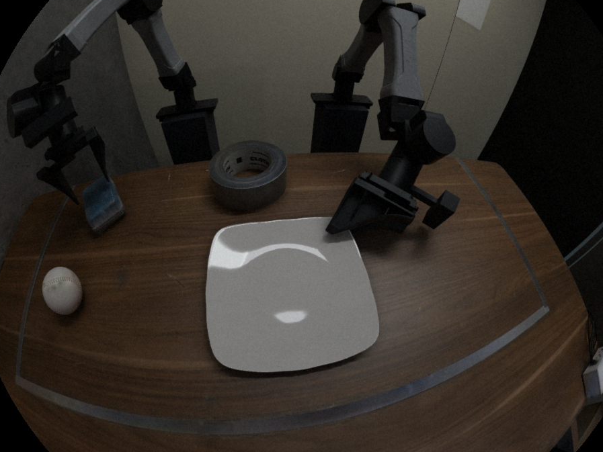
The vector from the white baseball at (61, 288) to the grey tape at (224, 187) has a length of twelve inches.
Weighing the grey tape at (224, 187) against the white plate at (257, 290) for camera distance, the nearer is the white plate.
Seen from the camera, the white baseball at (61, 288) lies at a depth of eight inches.
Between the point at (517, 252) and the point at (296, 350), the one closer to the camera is the point at (296, 350).
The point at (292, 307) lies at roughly eleven inches from the camera.
